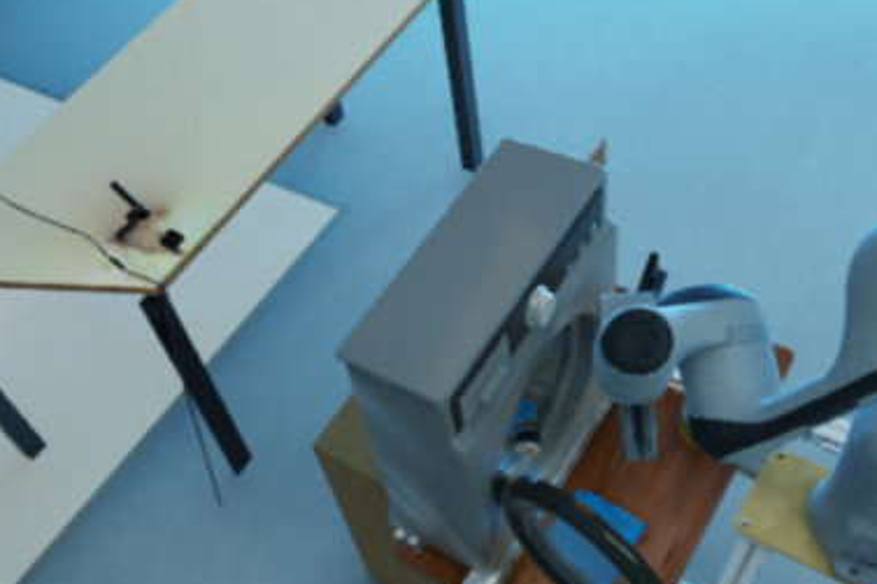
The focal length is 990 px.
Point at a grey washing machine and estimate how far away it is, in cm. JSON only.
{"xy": [403, 336], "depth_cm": 109.1}
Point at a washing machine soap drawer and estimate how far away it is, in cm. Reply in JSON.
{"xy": [494, 375], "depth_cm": 109.7}
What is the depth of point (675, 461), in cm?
146.1
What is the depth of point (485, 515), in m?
1.24
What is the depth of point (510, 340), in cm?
113.0
